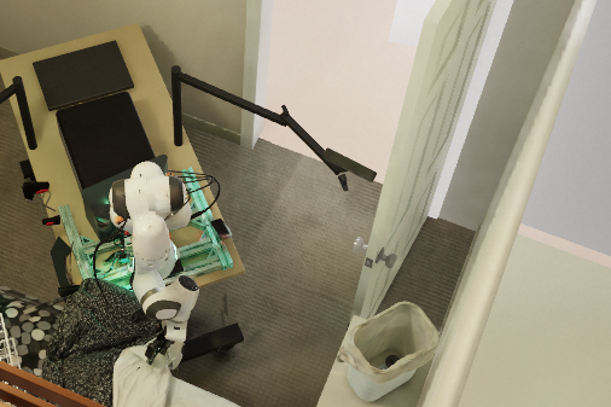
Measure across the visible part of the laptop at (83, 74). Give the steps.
Physical size ≈ 33.7 cm
Opposite edges: (41, 87), (125, 63)
Size in pixels = √((125 − 41)² + (87 − 63)²) = 87 px
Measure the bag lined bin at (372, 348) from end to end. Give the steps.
Physical size ≈ 32.8 cm
Opposite edges: (347, 373), (432, 323)
Size in pixels = √((432 − 347)² + (373 − 323)²) = 99 px
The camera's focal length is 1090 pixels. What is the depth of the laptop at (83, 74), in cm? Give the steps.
Distance from the camera = focal length × physical size / size in pixels = 1090 × 33.7 / 87 = 422.2 cm
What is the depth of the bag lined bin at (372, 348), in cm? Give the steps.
Distance from the camera = focal length × physical size / size in pixels = 1090 × 32.8 / 99 = 361.1 cm
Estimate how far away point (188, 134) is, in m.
4.93
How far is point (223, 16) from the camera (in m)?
4.25
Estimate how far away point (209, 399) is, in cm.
351.8
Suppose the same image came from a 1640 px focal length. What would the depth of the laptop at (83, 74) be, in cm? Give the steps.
Distance from the camera = focal length × physical size / size in pixels = 1640 × 33.7 / 87 = 635.3 cm
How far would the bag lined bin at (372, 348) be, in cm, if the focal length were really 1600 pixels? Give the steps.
Distance from the camera = focal length × physical size / size in pixels = 1600 × 32.8 / 99 = 530.1 cm
